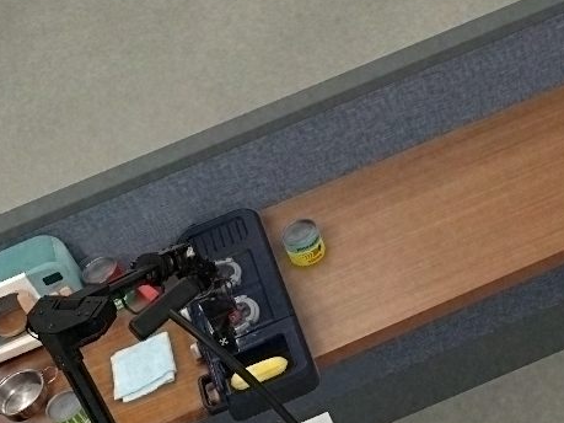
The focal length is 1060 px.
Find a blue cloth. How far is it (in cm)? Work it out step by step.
Location: (160, 369)
Opposite edges: (114, 380), (173, 355)
Span in pixels = √((173 − 114)² + (380 − 355)²) = 64 px
Physical span ≈ 10.4 cm
Depth = focal length × physical span ÷ span in pixels = 1060 × 10.4 ÷ 64 = 172.2 cm
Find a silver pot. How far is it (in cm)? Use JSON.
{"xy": [25, 397], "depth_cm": 176.5}
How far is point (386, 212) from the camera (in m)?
1.848
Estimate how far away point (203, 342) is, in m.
1.224
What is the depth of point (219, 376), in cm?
162.5
